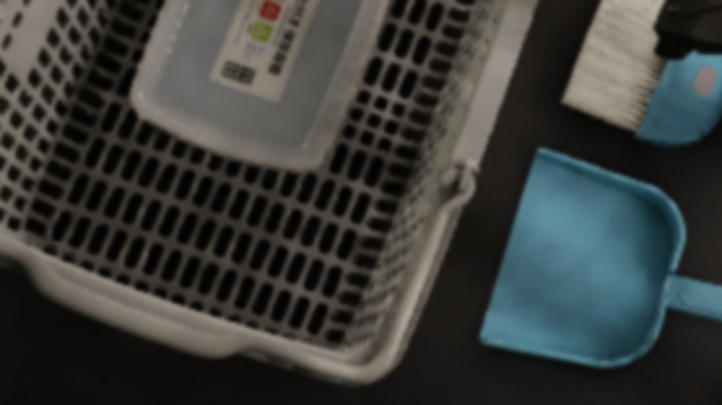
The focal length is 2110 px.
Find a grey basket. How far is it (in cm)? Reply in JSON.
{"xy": [437, 219], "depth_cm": 135.4}
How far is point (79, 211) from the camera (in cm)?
156.2
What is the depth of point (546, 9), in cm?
168.7
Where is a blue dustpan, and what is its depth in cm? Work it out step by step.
Location: (577, 271)
Edge pixels: (613, 365), (665, 194)
Size in the image = √((665 - 613)² + (365 - 194)²) = 179 px
True size ≈ 13.4 cm
Distance = focal length × true size / size in the image = 2110 × 13.4 / 179 = 158.0 cm
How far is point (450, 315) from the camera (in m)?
1.59
